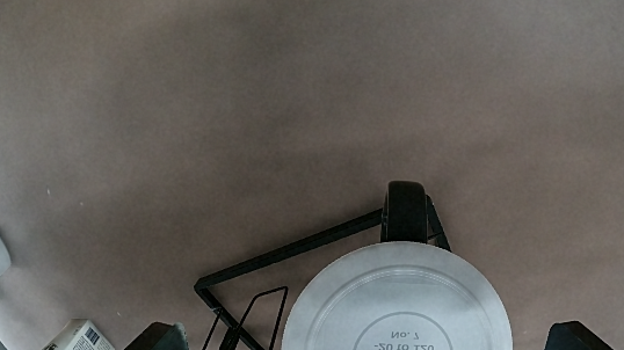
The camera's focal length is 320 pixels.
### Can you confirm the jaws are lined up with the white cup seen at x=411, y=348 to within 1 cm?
Nope

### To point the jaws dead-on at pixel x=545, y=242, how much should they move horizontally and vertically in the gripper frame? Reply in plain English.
Aligning the claw with pixel x=545, y=242 in gripper coordinates takes 15.4 cm right and 1.7 cm down.

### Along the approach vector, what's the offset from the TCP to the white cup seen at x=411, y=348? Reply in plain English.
Only counting the approach direction, the white cup seen at x=411, y=348 is forward of the fingertip plane by 2.2 cm.

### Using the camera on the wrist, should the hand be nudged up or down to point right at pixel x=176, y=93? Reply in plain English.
Pointing the TCP at pixel x=176, y=93 means moving it in the image up.

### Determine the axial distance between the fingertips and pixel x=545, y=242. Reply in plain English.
The forward offset of pixel x=545, y=242 from the gripper's fingertips along the tool axis is 15.0 cm.

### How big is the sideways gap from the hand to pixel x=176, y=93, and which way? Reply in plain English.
The left-right offset of pixel x=176, y=93 with respect to the end effector is 12.9 cm left.

